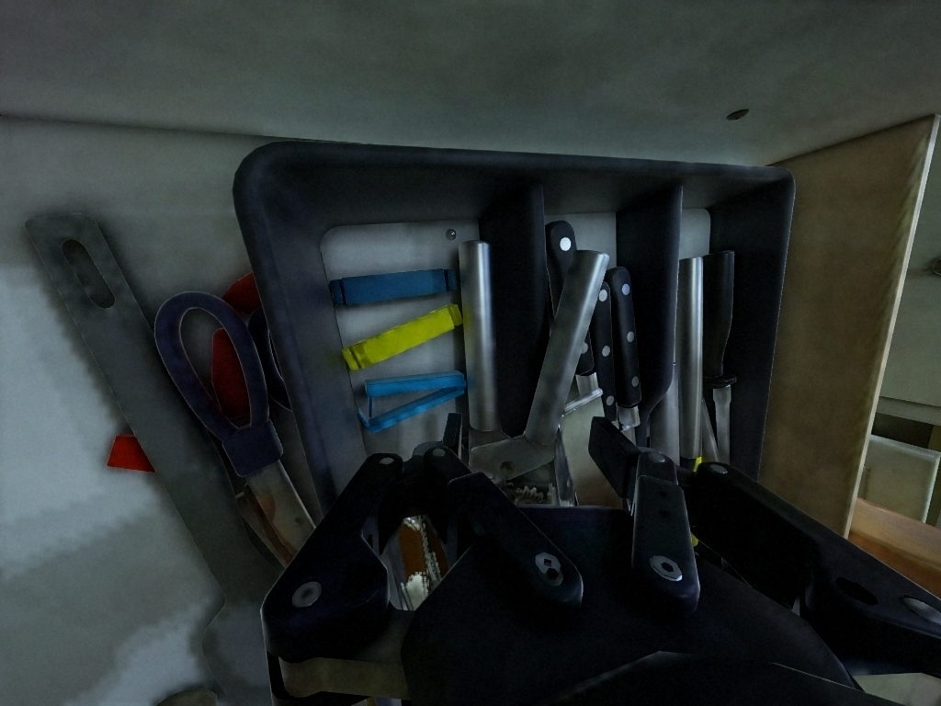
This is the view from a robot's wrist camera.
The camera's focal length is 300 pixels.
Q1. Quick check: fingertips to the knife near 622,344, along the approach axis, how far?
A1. 5.2 cm

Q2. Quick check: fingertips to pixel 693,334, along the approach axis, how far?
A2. 7.6 cm

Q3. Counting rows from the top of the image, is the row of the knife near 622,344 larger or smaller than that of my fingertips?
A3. smaller

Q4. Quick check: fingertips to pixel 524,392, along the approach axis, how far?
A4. 0.9 cm

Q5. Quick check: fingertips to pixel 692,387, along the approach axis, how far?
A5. 7.1 cm

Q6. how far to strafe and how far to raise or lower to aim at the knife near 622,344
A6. 7.7 cm right, 3.6 cm up

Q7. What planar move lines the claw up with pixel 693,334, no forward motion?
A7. 14.4 cm right, 4.0 cm up

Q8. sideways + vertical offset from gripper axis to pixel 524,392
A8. 0.2 cm right, 1.6 cm up

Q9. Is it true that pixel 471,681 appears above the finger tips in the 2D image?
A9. no

